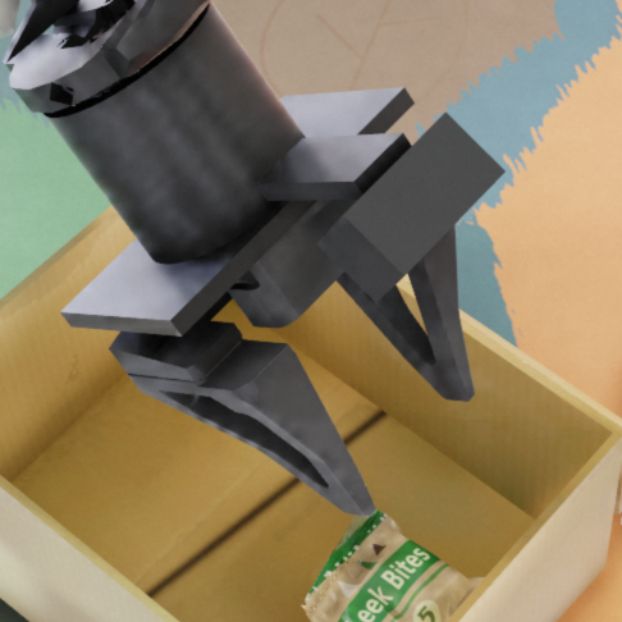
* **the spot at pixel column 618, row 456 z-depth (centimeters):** 76.2
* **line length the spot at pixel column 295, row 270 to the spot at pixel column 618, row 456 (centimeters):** 15.4
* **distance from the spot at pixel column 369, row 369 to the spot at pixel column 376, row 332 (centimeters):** 3.1
